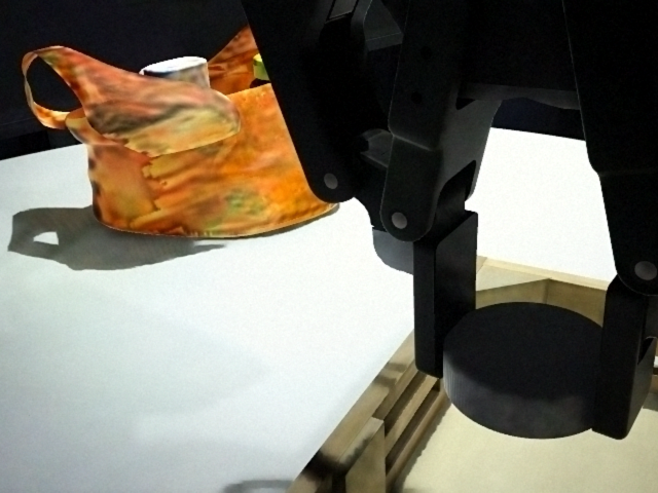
nearest pick (the bottle cap @ (x=532, y=377), the orange bag @ (x=202, y=148)): The bottle cap.
estimated depth of the spot at (x=214, y=413): 35 cm.
less depth (the spot at (x=496, y=99) vs the spot at (x=199, y=173)): The spot at (x=496, y=99).
the spot at (x=198, y=117) depth (from camera): 46 cm.
depth separation the spot at (x=263, y=15) to the spot at (x=505, y=223): 36 cm.
